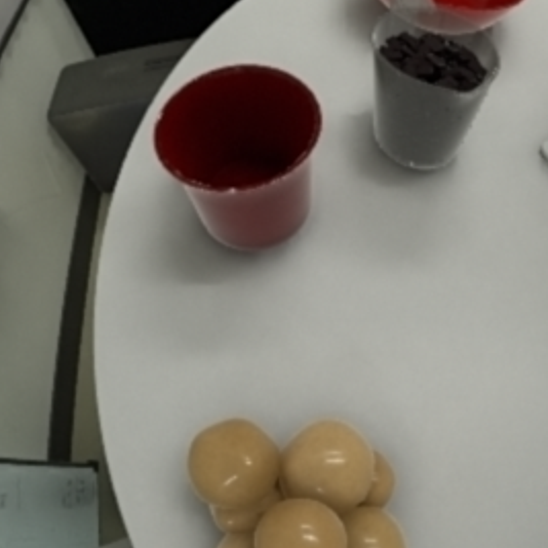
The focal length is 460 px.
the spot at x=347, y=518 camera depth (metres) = 0.20
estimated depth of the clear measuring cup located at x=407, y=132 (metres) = 0.28
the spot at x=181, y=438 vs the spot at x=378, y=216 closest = spot at x=181, y=438
